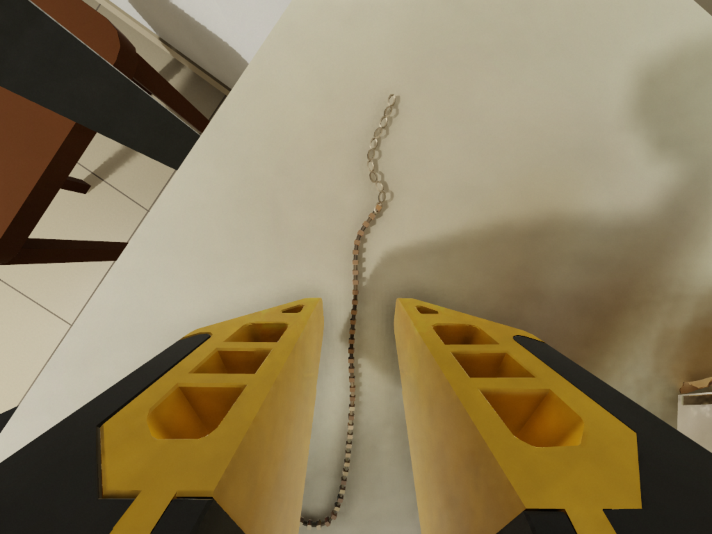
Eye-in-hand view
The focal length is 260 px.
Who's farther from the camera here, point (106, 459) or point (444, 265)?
point (444, 265)
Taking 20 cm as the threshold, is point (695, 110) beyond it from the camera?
no
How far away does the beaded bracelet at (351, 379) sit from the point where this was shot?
10.2 cm
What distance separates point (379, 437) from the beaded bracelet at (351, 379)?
2.9 cm
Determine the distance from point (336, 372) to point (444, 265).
6.2 cm
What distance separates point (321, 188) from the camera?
10.0 cm
